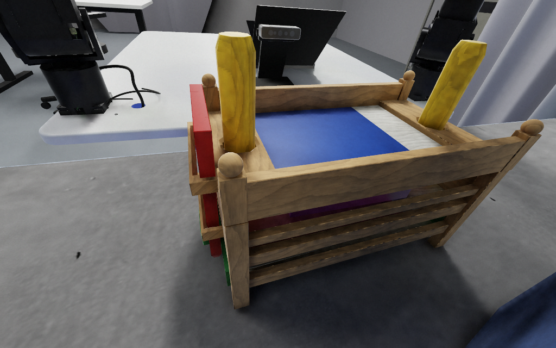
What is the depth value of the ladder seen at (x=206, y=159) (centimetres)? Round it. Leave out the unit. 10
From the camera, how far is the bunk bed seen at (x=380, y=153) (centimetres)? Round it. Leave out the unit. 14
How far does the point at (x=424, y=62) lie from the point of view of this shot (centimetres)? Round it. Leave out the unit. 44
Based on this photo, what's the distance between the point at (x=170, y=193) and the bunk bed seen at (x=380, y=153) (centimetres)? Round it. Leave out the unit. 19
In terms of depth, which comes first from the camera: the point at (x=182, y=176) or the point at (x=352, y=84)? point at (x=352, y=84)
